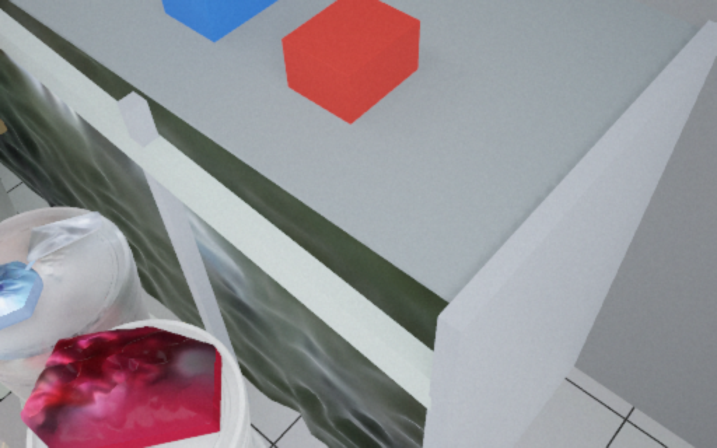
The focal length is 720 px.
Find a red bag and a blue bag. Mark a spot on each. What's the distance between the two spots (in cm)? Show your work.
Red bag: pixel (80, 405), depth ≈ 105.0 cm
Blue bag: pixel (16, 307), depth ≈ 118.7 cm
Difference in the image plane ≈ 20.3 cm
Depth difference = 118.7 − 105.0 = 13.7 cm
Straight-line distance = √(difference in the image plane² + depth difference²) = √(20.3² + 13.7²) = 24.5 cm
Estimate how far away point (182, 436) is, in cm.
103.2
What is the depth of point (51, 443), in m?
1.023
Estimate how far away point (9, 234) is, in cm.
131.4
